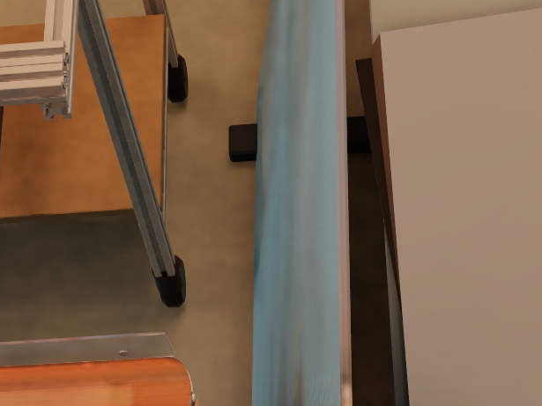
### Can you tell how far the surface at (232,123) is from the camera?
1.85m

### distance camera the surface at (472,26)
0.99m

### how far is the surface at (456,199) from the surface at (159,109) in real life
0.77m

